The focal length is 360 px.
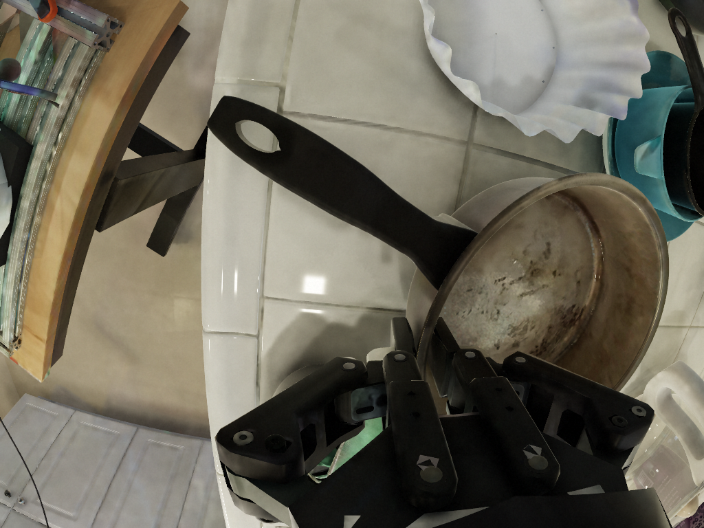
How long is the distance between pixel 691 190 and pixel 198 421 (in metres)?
1.685

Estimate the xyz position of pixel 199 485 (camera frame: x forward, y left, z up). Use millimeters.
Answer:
(1088, 571, -827)

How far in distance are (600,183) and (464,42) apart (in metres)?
0.112

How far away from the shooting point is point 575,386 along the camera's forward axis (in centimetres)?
9.8

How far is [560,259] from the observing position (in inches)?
7.93

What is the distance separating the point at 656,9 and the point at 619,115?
0.182 meters

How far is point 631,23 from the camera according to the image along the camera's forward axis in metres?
0.122

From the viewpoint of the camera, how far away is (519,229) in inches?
7.50

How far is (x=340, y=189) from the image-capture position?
0.126 m

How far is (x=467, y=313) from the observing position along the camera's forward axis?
0.672 ft

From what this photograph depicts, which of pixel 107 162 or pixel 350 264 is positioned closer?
pixel 350 264

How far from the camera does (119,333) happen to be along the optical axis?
1212mm

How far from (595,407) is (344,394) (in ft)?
0.268

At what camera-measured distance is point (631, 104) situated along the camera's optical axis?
0.582ft

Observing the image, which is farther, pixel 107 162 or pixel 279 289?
pixel 107 162

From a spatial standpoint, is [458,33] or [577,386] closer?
[577,386]

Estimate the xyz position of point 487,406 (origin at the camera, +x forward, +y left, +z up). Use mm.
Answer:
(88, -37, -39)
